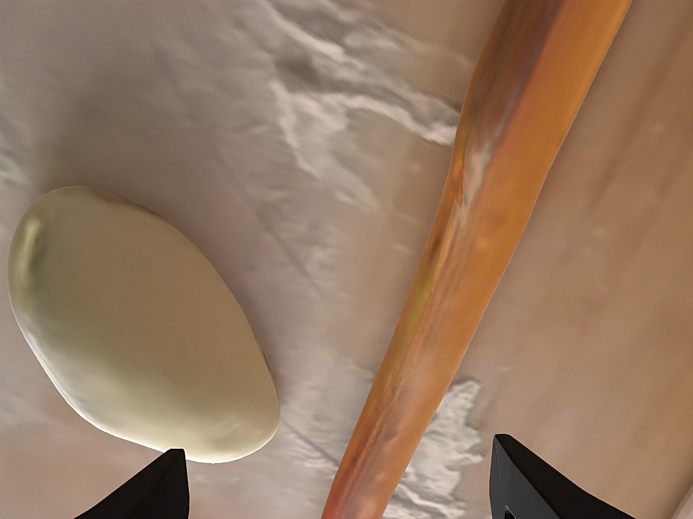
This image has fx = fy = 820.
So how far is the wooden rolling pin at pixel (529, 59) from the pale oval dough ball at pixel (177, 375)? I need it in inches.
5.2 inches

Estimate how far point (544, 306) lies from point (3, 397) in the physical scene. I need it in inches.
7.7 inches

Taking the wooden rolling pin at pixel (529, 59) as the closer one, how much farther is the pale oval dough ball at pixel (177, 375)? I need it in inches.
1.7 inches

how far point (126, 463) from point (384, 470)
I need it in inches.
4.1 inches

